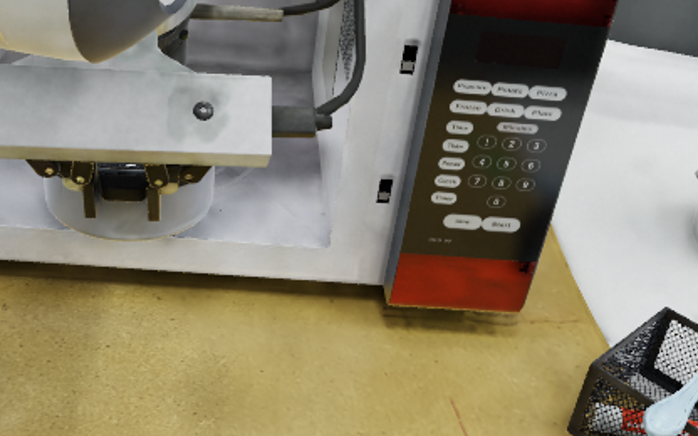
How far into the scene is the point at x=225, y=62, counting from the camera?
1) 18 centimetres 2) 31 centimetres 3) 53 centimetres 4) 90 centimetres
4
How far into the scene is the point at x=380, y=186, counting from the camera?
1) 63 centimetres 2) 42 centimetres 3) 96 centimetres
1
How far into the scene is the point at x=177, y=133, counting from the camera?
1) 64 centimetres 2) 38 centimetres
2
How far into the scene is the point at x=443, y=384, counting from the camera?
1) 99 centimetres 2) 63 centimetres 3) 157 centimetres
2
